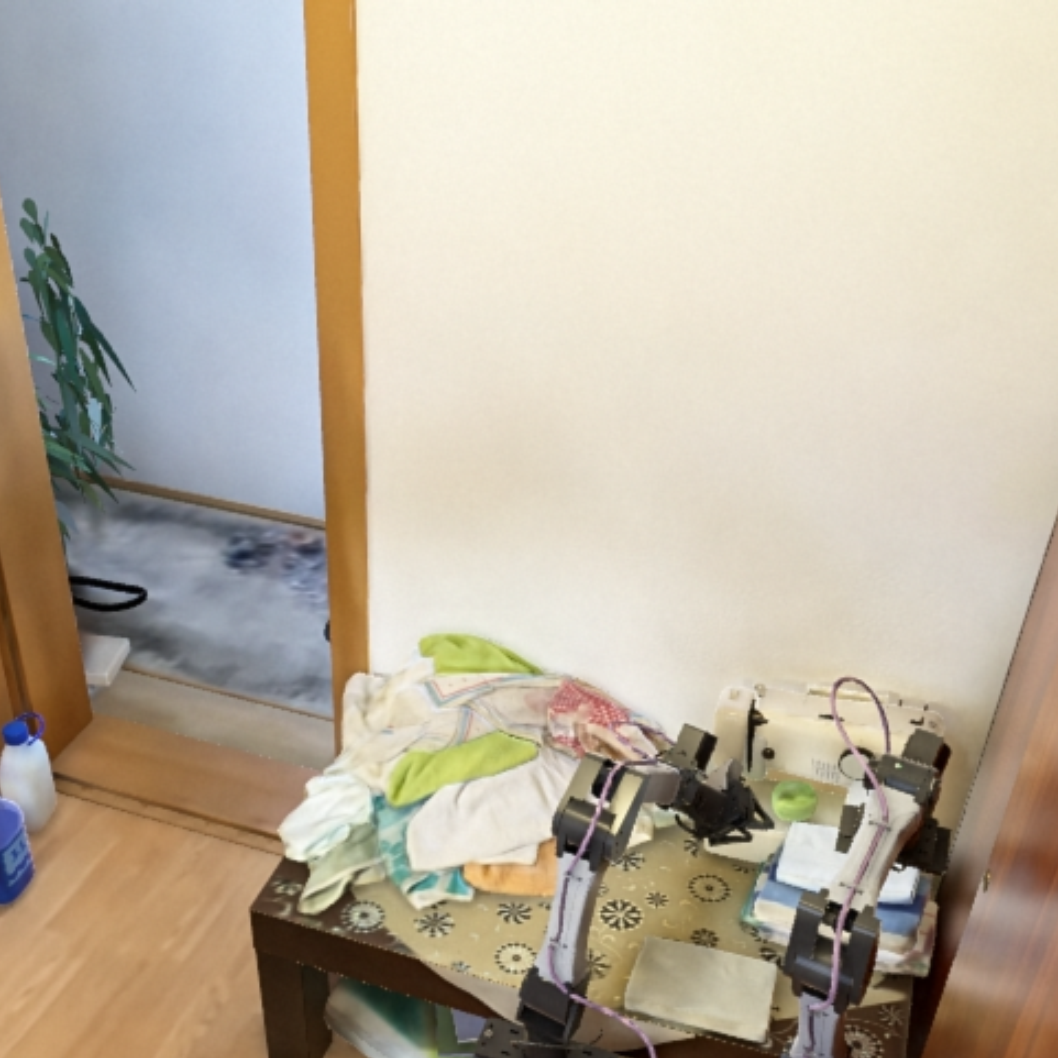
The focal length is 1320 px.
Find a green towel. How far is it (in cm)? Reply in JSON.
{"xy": [410, 786], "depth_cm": 221.3}
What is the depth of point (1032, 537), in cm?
193.7
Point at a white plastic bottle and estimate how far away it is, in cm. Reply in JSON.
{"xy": [23, 751], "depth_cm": 285.6}
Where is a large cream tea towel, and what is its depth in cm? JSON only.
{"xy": [392, 704], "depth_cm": 230.3}
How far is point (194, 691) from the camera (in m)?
3.40
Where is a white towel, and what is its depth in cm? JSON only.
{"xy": [513, 823], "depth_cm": 221.9}
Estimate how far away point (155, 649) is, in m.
3.53
